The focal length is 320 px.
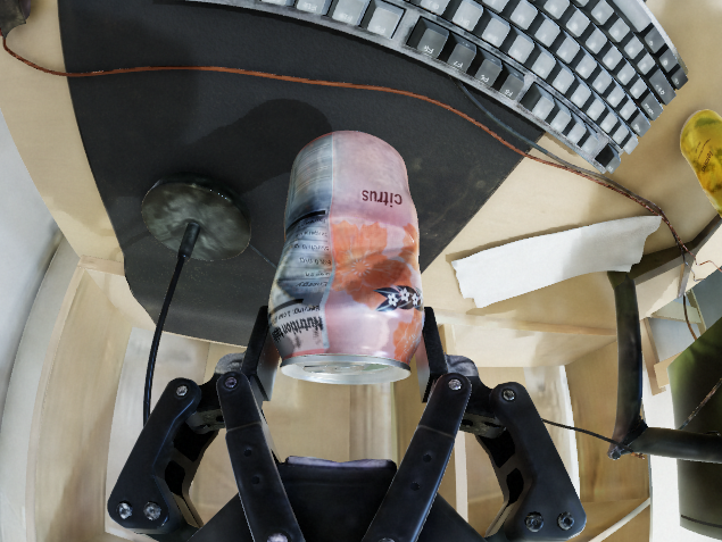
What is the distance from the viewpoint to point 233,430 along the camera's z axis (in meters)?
0.08

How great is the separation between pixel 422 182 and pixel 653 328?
1803 millimetres

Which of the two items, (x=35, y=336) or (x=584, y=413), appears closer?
(x=35, y=336)

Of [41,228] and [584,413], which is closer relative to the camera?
[41,228]

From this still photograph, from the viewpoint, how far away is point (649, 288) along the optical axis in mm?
455

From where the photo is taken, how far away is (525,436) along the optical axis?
8.0cm

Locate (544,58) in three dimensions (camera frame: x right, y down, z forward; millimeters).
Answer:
(108, -126, 138)

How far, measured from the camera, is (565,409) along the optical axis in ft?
2.60

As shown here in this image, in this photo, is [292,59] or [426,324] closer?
[426,324]

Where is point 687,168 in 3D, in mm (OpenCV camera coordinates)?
(378, -119, 217)

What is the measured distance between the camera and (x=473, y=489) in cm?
57.9

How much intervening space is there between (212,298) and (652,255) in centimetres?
67.2

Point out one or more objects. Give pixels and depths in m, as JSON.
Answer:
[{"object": "pink soda can", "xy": [353, 272], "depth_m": 0.122}, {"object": "black desk lamp", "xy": [191, 215], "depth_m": 0.276}, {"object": "keyboard cable", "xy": [457, 84], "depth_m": 0.188}, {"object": "white folded paper", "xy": [506, 275], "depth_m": 0.408}]

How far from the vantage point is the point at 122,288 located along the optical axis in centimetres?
40.7

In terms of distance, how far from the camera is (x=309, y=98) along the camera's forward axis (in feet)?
0.67

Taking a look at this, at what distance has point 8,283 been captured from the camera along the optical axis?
410mm

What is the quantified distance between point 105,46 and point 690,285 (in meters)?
1.02

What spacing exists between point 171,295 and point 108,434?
0.47 metres
